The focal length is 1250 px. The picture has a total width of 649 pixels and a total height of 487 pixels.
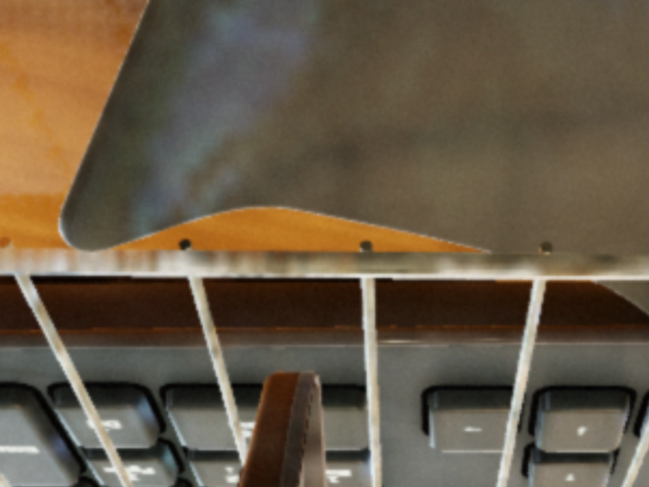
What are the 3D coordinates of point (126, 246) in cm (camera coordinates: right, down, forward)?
(-3.1, 0.1, 20.1)

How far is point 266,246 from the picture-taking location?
0.654 ft

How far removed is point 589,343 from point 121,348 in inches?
2.91

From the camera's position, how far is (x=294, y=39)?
128 millimetres

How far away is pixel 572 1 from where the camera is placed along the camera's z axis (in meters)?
0.133

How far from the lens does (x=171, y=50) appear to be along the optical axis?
0.118 m

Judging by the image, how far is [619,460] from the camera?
0.232 meters

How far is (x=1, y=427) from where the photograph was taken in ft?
0.727

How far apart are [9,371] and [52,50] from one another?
0.234 feet

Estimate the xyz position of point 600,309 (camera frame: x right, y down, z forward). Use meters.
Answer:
(0.044, 0.010, 0.196)

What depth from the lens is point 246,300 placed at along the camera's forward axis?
203 millimetres

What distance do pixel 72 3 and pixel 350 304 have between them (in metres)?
0.071

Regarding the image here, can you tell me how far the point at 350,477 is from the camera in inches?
9.21

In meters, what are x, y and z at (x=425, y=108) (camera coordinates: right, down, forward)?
(0.012, -0.015, 0.143)

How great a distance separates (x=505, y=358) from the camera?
200 mm

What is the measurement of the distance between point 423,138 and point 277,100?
2.1 centimetres

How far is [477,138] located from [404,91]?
0.041 ft
